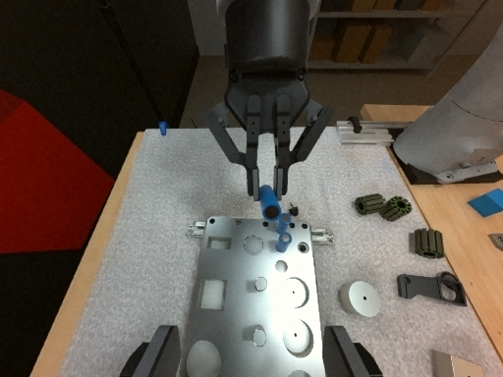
What is the depth gap between the gripper fingertips and the round grey metal block @ (363, 292), along the approach direction only?
[a] 18.0 cm [b] 8.6 cm [c] 37.5 cm [d] 4.1 cm
a
Relative to the hand, does the stator @ (422, 240) fall on the left or right?
[a] left [b] right
b
how far r the fingers from the dark grey bracket @ (429, 284)
[a] 18.4 cm [b] 8.7 cm [c] 82.1 cm [d] 38.9 cm
d
How far left or right of the fingertips is the round grey metal block @ (363, 292)?
[a] left 17.7 cm [b] right 17.7 cm
b
Tell me the sideways distance I'd have to cover to line up with the spot at pixel (393, 206).
[a] right 27.6 cm [b] left 27.6 cm
a
